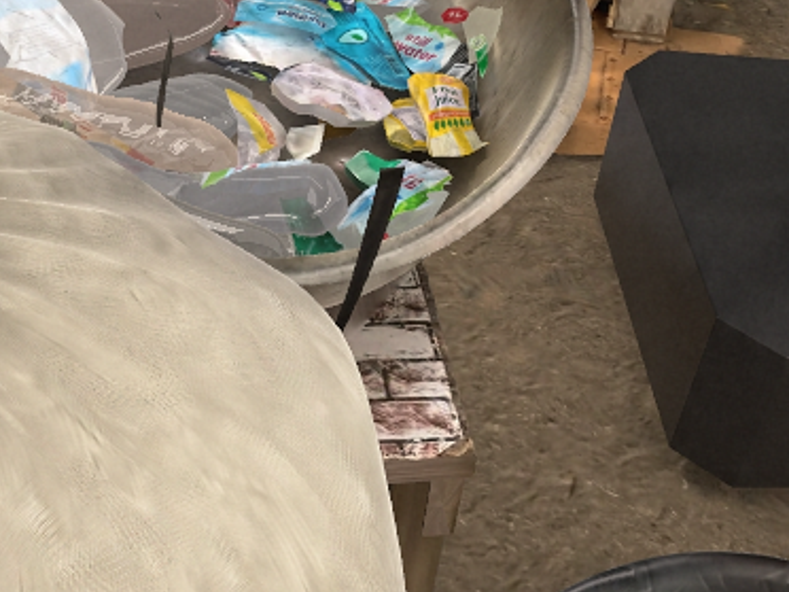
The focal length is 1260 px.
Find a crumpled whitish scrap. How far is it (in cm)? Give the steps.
Pixel: (336, 102)
Edge pixels: (277, 76), (383, 118)
Size in the image = sqrt((383 - 277)**2 + (118 - 76)**2) = 114 px
Physical size ~ 8.6 cm
Depth = focal length * physical size / size in the image = 1260 * 8.6 / 114 = 95.1 cm
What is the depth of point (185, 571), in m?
0.396
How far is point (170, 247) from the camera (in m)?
0.511
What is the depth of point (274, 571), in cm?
42.0
